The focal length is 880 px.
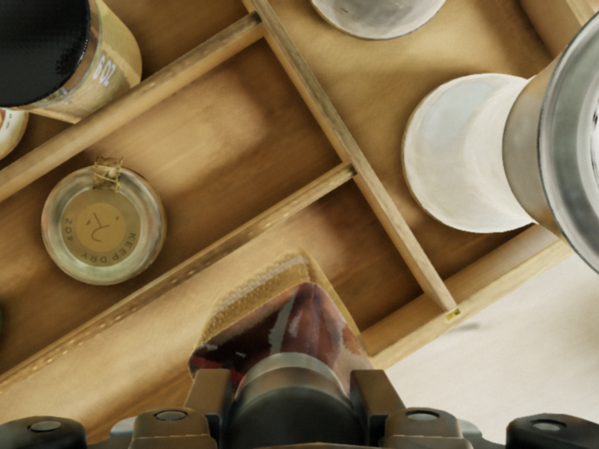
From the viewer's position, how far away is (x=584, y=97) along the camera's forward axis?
169 millimetres

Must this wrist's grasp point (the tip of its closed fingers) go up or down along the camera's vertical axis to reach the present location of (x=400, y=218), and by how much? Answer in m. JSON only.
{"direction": "up", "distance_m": 0.043}

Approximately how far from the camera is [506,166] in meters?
0.22

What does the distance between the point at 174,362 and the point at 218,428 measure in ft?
0.71

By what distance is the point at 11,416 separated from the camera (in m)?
0.36

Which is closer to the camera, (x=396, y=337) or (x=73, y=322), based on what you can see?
(x=396, y=337)

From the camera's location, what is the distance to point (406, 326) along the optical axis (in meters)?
0.33

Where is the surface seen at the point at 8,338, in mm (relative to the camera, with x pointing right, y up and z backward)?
(-119, -47, -359)

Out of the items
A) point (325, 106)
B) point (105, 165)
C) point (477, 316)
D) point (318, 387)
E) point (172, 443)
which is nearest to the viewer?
point (172, 443)

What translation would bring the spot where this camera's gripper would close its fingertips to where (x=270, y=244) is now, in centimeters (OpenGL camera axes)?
(-1.0, 3.3, -17.3)

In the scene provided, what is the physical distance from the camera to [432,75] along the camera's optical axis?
35.6 centimetres

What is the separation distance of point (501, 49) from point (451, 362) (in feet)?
0.43

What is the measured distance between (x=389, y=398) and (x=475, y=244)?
209 mm

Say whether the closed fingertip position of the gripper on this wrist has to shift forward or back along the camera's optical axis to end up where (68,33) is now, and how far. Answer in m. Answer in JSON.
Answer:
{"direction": "forward", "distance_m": 0.062}

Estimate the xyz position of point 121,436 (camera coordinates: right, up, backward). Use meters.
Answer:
(-0.030, -0.035, -0.146)

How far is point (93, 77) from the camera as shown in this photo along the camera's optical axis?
10.90 inches

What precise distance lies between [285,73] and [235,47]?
28 millimetres

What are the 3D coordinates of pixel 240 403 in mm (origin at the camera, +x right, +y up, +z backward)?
(-11, -33, -162)

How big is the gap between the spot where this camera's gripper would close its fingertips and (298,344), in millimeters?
18

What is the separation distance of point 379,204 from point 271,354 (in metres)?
0.13

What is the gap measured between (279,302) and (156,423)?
0.08 metres

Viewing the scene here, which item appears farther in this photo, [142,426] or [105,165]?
[105,165]

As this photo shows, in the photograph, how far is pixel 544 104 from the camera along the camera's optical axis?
170 millimetres

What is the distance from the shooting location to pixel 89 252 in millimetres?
347

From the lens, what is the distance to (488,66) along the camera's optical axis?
0.36m

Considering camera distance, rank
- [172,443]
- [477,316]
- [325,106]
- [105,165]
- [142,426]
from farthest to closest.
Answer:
1. [477,316]
2. [105,165]
3. [325,106]
4. [142,426]
5. [172,443]

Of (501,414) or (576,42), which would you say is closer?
(576,42)
